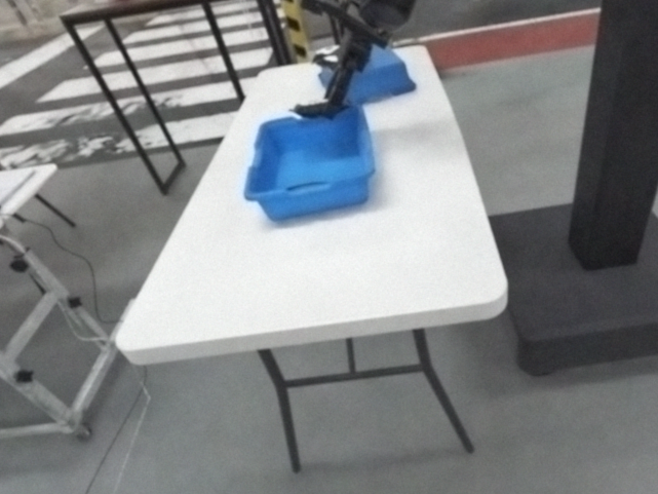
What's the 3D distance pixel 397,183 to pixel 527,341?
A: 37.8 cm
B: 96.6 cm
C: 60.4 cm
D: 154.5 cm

C

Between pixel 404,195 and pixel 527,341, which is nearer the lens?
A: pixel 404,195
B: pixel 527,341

A

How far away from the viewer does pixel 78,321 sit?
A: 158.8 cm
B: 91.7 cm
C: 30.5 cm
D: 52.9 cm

A

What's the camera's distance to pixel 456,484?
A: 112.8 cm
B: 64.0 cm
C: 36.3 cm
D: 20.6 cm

A

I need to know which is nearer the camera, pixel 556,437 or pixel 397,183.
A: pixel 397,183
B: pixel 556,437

A

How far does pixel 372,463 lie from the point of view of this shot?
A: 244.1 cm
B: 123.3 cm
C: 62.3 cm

B

